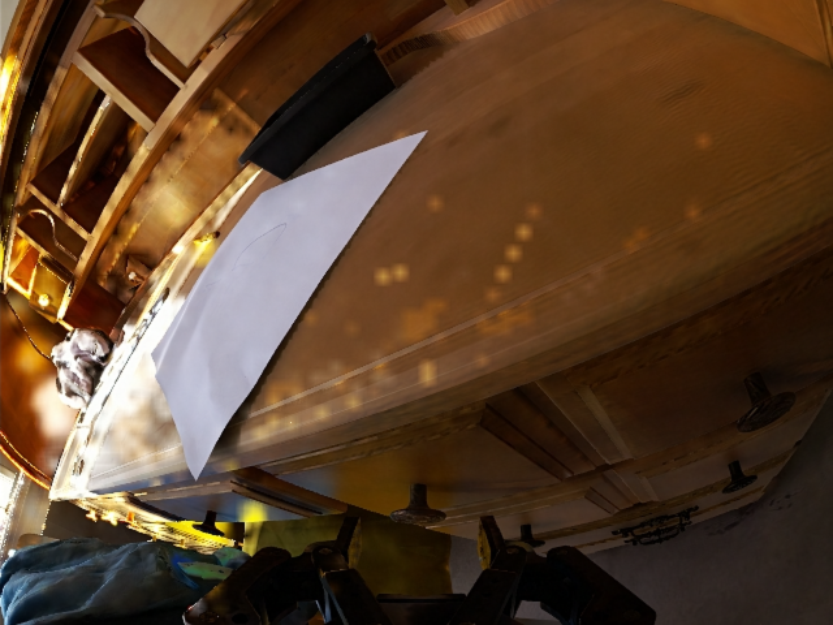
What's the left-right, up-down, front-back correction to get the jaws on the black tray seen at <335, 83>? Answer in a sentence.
In gripper coordinates, the offset from the fingertips to the black tray is 2.8 inches to the left, 12.5 inches up and 3.9 inches forward.
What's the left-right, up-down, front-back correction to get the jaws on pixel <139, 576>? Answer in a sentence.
To land the fingertips on pixel <139, 576>, translate the gripper 9.3 inches to the left, 4.3 inches down and 2.3 inches forward.
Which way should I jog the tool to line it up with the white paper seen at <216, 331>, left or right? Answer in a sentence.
The lateral correction needed for the white paper is to the left.
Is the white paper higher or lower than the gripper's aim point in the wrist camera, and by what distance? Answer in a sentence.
In the gripper's frame, the white paper sits relative to its pointing line, up or down, at 4.0 inches up.
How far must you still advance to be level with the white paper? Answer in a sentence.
The white paper lies ahead of the gripper tips, along the gripper axis, by 1.9 inches.
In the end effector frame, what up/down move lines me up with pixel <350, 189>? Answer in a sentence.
In the eye-in-hand camera, the up/down gap between the gripper's aim and pixel <350, 189> is 7.3 inches up.
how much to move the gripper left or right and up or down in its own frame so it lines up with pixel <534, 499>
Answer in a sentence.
The alignment correction needed for pixel <534, 499> in gripper coordinates is 3.3 inches to the right and 0.7 inches down.
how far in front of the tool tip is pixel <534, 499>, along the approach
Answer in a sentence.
The approach-axis offset between the TCP and pixel <534, 499> is 3.2 inches.
